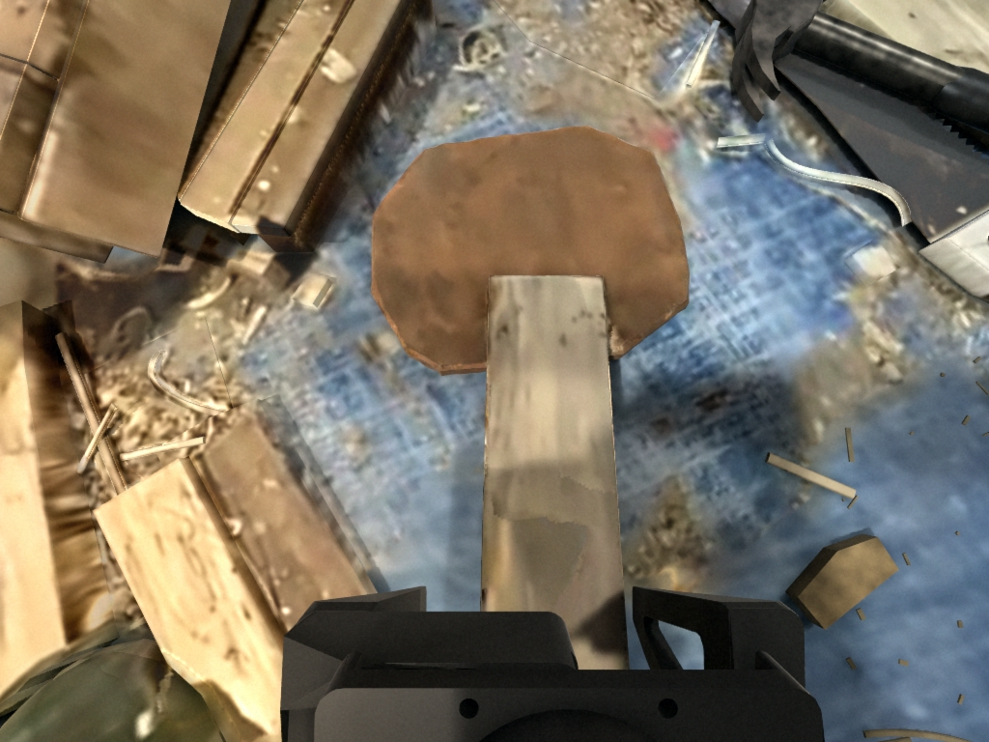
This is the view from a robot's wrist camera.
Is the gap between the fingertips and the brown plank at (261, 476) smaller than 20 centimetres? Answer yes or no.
Yes
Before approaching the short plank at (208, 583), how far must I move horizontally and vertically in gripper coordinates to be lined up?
16.5 centimetres left / 1.1 centimetres down
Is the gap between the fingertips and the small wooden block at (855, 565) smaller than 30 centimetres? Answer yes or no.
Yes
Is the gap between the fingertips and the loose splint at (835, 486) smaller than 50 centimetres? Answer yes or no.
Yes
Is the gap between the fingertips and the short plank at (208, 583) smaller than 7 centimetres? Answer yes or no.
No
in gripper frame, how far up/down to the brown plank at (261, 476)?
4.1 centimetres up
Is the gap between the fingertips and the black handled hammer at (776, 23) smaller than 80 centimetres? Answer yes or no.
Yes
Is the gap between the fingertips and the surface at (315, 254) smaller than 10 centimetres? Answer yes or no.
No
